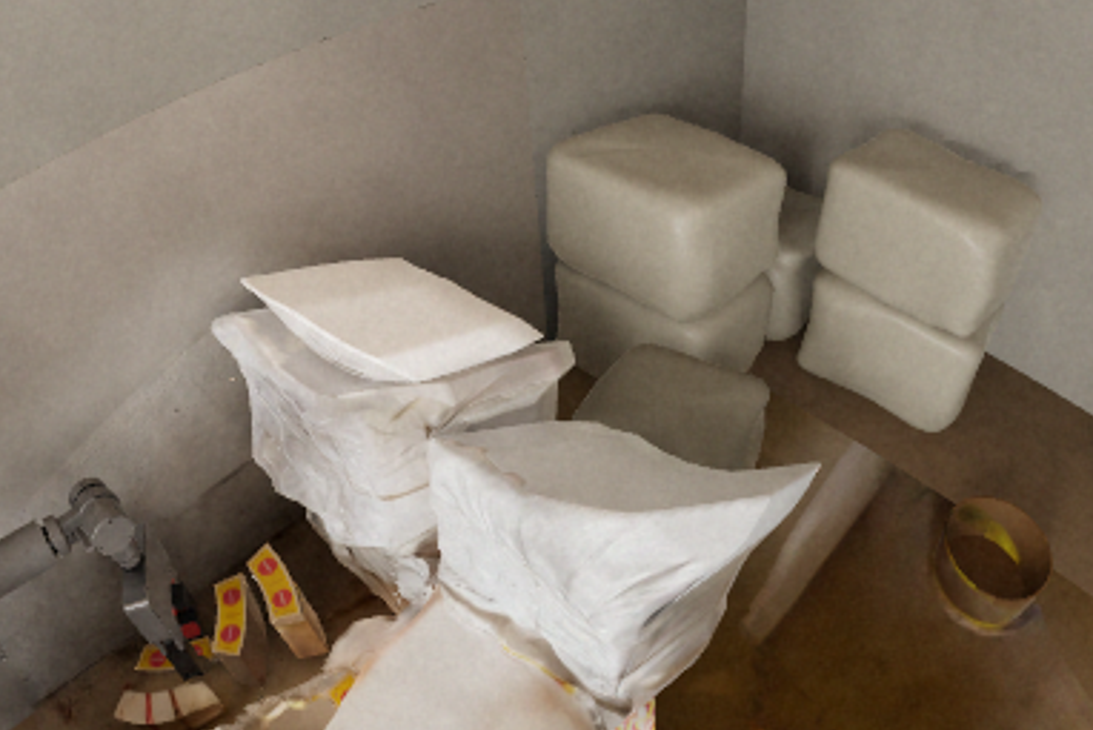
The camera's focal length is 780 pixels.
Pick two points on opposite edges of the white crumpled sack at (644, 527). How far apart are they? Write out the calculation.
Physical span ~ 40.9 cm
Edge pixels: (501, 429), (730, 586)
Span in the image = sqrt((730 - 501)**2 + (586 - 429)**2) = 278 px
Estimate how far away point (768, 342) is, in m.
1.84
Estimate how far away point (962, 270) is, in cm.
128.1
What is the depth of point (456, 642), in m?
1.12
